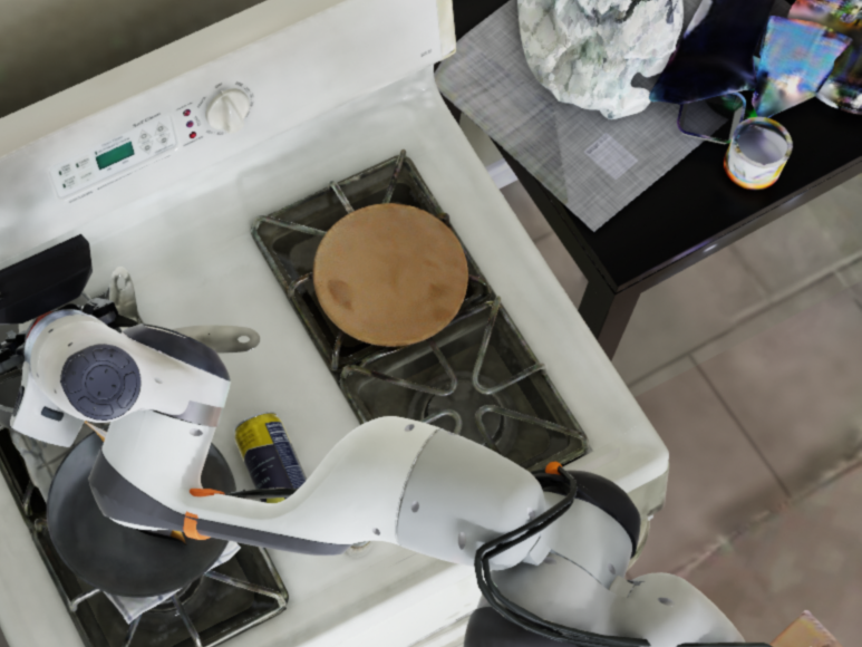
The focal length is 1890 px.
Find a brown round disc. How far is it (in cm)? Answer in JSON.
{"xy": [380, 291], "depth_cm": 219.6}
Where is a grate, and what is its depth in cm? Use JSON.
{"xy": [475, 375], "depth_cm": 216.1}
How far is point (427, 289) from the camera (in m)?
2.197
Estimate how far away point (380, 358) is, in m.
2.211
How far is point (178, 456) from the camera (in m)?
1.735
